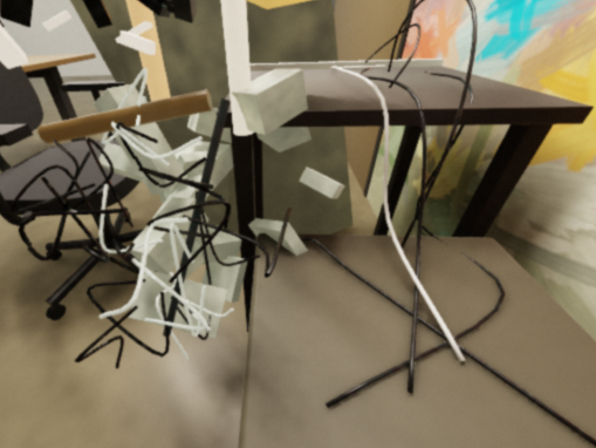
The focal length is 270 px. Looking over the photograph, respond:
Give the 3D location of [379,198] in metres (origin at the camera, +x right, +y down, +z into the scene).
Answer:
(0.379, -0.139, 1.486)

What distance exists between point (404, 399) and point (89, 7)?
52.5 centimetres

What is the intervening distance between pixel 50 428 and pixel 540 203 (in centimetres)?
129.6

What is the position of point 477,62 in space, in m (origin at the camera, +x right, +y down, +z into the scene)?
(0.462, -0.446, 0.822)

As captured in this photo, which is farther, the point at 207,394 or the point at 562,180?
the point at 207,394

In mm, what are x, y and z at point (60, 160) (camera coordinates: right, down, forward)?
(-886, -236, 818)

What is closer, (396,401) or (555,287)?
(396,401)

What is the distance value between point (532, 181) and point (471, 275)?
303mm

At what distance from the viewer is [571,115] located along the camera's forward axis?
1.721 feet

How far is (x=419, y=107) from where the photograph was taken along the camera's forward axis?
0.492m

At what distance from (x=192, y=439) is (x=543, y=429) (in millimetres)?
708

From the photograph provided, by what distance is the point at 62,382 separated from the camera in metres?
0.699

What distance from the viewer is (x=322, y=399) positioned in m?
0.334

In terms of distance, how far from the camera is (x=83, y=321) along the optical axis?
2.790 feet

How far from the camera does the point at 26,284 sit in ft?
3.059

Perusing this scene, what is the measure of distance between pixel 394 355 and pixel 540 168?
53.6 centimetres

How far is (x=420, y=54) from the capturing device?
3.606ft

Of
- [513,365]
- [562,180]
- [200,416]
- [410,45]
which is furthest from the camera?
[410,45]

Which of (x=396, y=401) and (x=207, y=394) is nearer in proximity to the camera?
(x=396, y=401)

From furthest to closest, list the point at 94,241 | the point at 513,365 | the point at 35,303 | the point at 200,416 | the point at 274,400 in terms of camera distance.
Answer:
1. the point at 35,303
2. the point at 200,416
3. the point at 513,365
4. the point at 274,400
5. the point at 94,241

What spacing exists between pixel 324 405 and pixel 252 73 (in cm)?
84.6

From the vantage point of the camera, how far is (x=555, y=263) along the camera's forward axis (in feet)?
2.061

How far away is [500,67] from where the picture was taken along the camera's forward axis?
748mm
